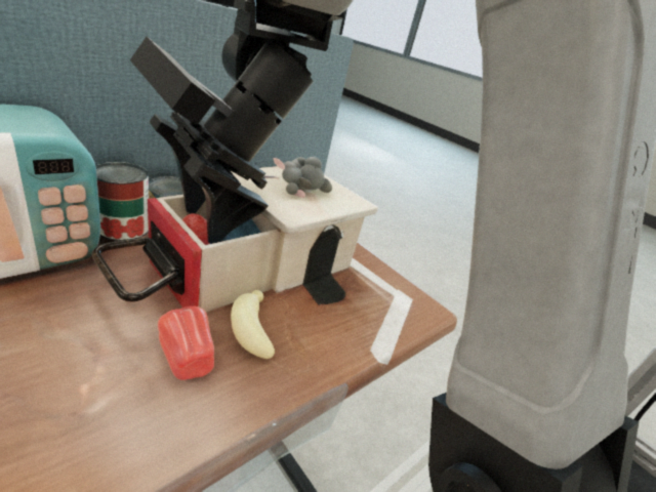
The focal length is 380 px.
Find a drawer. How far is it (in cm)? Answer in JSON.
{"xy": [175, 255], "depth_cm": 39.3}
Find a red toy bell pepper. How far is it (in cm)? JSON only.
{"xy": [191, 338], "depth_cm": 33.3}
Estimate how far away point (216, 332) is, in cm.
39.6
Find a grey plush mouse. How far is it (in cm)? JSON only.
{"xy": [299, 173], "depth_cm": 47.6}
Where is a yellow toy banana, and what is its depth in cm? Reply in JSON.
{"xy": [257, 339], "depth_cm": 37.2}
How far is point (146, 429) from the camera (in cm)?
29.7
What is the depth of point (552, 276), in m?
0.143
